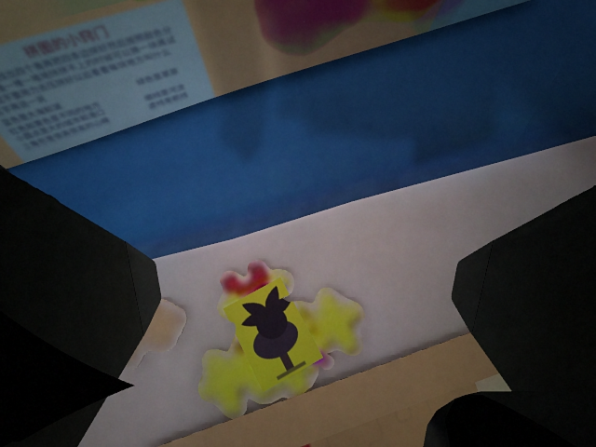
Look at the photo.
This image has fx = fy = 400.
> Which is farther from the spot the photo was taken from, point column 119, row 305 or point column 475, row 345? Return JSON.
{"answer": "point column 475, row 345"}
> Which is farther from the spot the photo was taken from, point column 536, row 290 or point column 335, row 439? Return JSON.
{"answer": "point column 335, row 439"}
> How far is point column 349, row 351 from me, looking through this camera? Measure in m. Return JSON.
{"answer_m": 0.168}
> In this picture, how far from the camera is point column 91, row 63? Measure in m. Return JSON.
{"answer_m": 0.171}
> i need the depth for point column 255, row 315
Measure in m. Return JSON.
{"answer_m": 0.173}
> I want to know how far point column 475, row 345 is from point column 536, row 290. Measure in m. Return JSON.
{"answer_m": 0.106}
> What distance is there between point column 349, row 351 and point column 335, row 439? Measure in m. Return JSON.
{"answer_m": 0.033}
